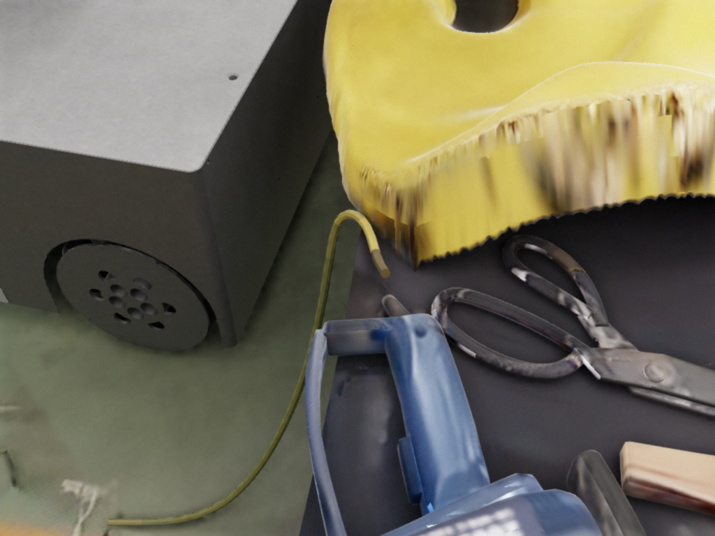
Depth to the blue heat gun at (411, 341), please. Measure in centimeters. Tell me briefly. Its depth is about 50.7 centimeters.
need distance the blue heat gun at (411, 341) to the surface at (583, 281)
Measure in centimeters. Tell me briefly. Approximately 14.8 centimeters.
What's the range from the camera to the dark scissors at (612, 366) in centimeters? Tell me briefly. Somewhere near 52.2 centimeters.
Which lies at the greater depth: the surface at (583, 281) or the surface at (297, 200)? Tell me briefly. The surface at (297, 200) is the farther one.
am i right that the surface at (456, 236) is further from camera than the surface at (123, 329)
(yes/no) no
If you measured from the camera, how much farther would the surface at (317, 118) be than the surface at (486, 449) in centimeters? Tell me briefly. Roughly 58.3 centimeters farther from the camera.
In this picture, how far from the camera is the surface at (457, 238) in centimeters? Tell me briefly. Somewhere near 56.6 centimeters.
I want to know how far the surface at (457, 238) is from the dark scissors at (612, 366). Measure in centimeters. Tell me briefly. Straight line: 13.6 centimeters.
